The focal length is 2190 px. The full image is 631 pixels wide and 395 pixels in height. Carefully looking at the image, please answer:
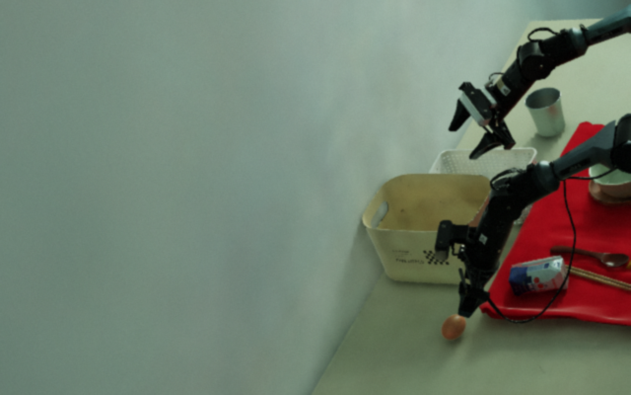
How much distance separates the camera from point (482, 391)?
3.938m

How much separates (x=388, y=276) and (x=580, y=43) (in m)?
0.599

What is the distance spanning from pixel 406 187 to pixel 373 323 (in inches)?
11.87

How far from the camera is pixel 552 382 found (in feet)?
12.786

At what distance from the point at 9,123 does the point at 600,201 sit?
4.597ft

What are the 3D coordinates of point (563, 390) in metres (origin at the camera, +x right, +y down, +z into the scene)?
(0.439, 0.341, 3.871)

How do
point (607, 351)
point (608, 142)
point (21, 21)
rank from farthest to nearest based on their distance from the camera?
1. point (607, 351)
2. point (608, 142)
3. point (21, 21)

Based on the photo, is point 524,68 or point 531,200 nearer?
point 531,200

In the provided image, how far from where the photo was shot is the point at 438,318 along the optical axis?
4153 mm

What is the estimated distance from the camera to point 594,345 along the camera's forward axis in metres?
3.945

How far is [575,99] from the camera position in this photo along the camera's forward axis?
15.140 feet

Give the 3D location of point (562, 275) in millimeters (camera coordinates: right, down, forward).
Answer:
(460, 144, 4074)

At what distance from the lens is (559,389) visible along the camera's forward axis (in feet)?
12.717

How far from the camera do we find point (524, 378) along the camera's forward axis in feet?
12.896

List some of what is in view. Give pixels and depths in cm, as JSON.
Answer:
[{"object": "silver metal cup", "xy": [544, 108], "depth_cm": 447.7}, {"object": "brown wooden spoon", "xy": [616, 261], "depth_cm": 411.1}, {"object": "brown egg", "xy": [452, 325], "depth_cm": 406.1}]

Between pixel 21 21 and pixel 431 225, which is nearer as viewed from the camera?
pixel 21 21

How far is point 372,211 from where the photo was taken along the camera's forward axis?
428.3 cm

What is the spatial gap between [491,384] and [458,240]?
12.14 inches
